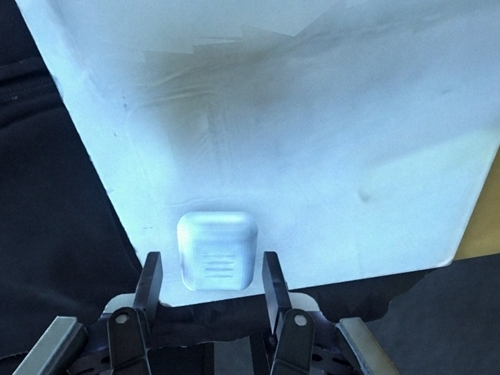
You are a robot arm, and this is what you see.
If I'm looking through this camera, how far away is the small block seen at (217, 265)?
~13.6 cm
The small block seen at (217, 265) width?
~4.1 cm
